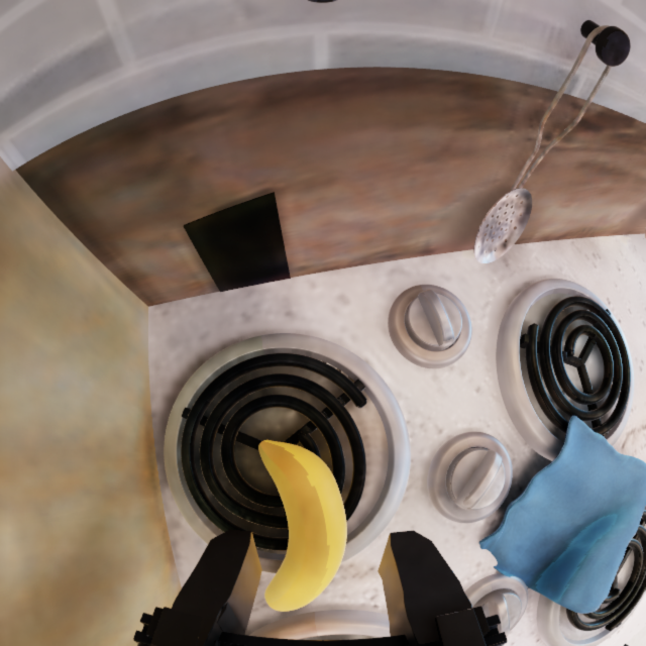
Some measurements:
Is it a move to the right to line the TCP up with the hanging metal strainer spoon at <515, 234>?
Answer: Yes.
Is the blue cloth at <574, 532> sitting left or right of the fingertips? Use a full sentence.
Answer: The blue cloth at <574, 532> is positioned to the gripper's right.
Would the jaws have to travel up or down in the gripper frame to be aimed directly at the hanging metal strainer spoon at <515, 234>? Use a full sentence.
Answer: For pointing at the hanging metal strainer spoon at <515, 234>, the required vertical shift in the end effector's frame is up.
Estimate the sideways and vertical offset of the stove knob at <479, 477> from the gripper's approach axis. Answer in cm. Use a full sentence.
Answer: To center the stove knob at <479, 477> on the tool axis, the gripper moves 8.2 cm to the right and 1.8 cm down.
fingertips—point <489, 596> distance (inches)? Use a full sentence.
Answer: The distance from the fingertips to point <489, 596> is 5.1 in.
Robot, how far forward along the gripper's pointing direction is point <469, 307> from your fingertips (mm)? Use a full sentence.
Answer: Ignoring sideways offset, point <469, 307> is ahead of the fingertips along the tool axis by 124 mm.
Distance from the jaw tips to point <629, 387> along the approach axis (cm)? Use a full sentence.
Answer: The forward offset of point <629, 387> from the gripper's fingertips along the approach axis is 6.8 cm.
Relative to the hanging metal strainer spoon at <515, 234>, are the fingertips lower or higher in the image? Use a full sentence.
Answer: The fingertips are lower in the image.
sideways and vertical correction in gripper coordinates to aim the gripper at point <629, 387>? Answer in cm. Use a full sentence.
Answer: The sideways and vertical offset from the gripper's axis to point <629, 387> is 21.9 cm to the right and 1.2 cm up.
